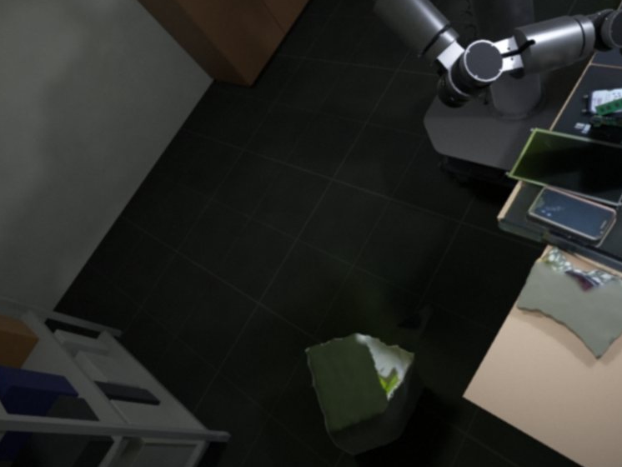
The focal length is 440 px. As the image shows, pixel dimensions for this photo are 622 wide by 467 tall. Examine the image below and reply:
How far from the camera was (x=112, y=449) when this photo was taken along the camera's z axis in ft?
5.158

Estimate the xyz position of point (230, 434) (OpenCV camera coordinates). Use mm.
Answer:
(-348, 878, 1979)

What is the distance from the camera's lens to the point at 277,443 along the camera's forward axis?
1.854 metres

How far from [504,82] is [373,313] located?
1.036 m

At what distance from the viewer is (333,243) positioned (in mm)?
2135

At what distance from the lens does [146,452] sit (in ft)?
5.603

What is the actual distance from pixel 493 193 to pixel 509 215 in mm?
905

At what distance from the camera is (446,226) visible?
73.96 inches

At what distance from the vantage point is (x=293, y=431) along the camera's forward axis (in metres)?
1.839

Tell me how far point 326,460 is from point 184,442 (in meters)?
0.592

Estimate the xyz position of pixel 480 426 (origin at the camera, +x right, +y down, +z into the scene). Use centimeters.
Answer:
(59.3, 67.0, 150.8)

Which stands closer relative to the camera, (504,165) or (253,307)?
(504,165)

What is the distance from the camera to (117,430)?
151.1 centimetres

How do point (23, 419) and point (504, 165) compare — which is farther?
point (504, 165)

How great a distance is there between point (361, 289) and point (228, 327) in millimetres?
728

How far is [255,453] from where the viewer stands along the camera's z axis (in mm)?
1883

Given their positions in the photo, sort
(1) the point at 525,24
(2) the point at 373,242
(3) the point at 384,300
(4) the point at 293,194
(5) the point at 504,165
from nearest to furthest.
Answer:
(1) the point at 525,24
(5) the point at 504,165
(3) the point at 384,300
(2) the point at 373,242
(4) the point at 293,194
